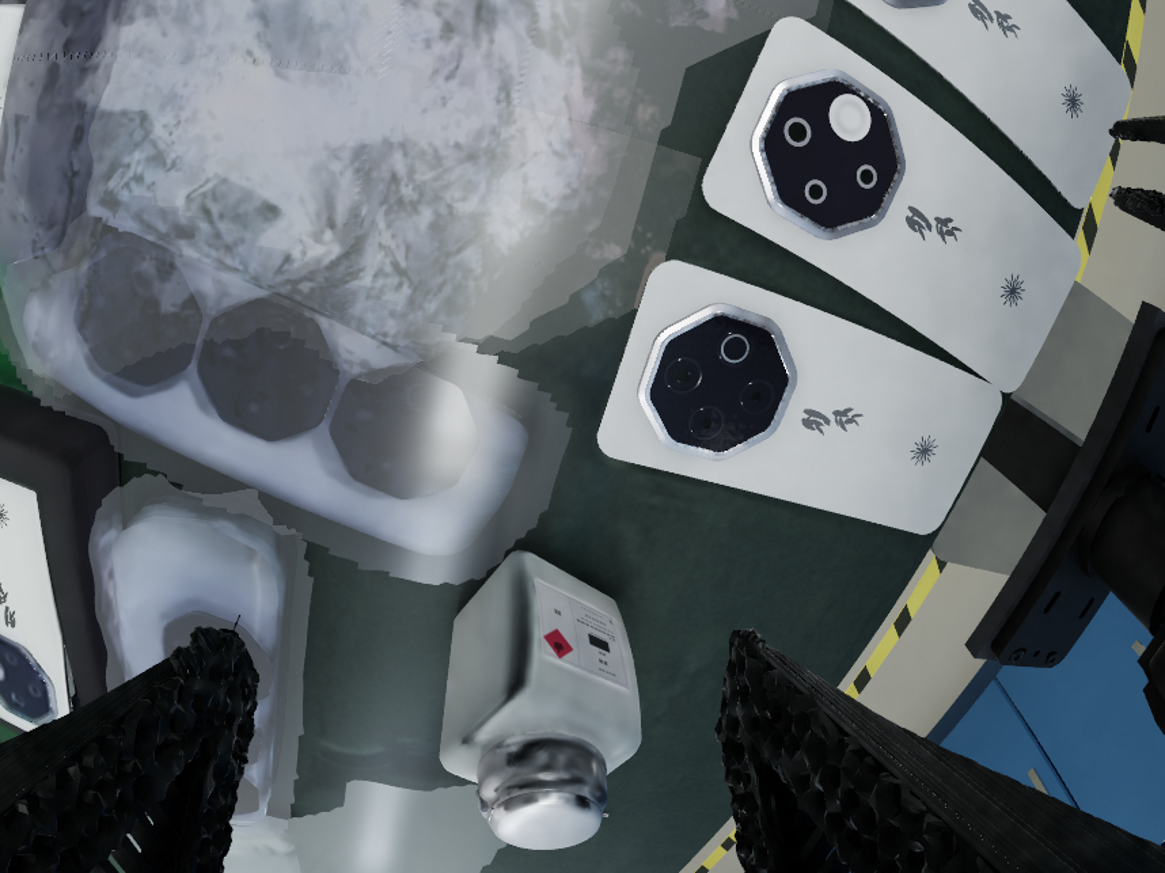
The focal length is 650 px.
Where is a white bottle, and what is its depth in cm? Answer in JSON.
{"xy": [532, 610], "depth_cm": 21.5}
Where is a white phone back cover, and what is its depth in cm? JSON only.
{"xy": [926, 245], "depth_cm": 19.1}
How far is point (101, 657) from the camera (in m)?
0.246
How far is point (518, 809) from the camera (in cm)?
17.1
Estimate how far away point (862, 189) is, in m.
0.183
